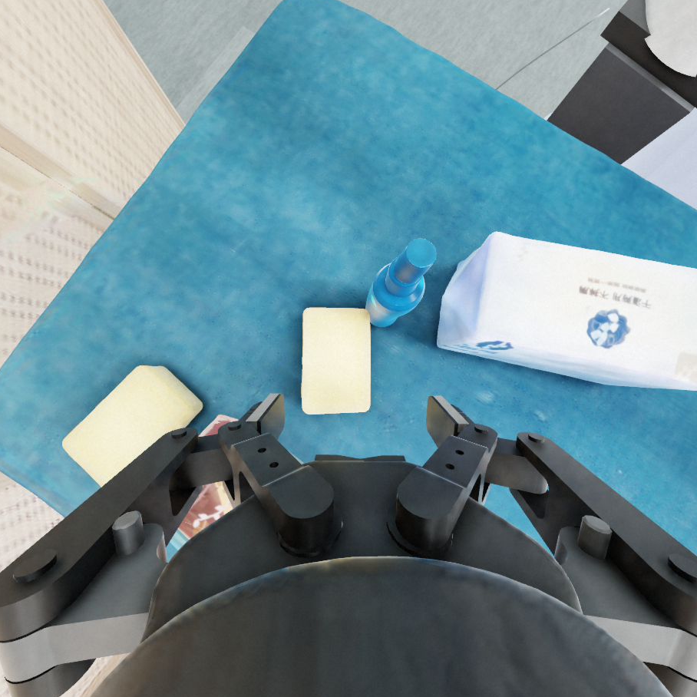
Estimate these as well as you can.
(1) Which of pixel column 94, row 323 and the yellow sponge near column 335, row 384 is at the front, depth-wise? Format: JSON
Solution: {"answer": "yellow sponge near column 335, row 384"}
(2) Based on this photo, what's the distance between the small blue bottle near column 393, row 298 and pixel column 94, row 323? [inches] Format: JSON
Solution: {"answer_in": 13.5}
(3) For this image, determine the depth of pixel column 345, row 87. [inches] Format: JSON
Solution: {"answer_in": 12.2}
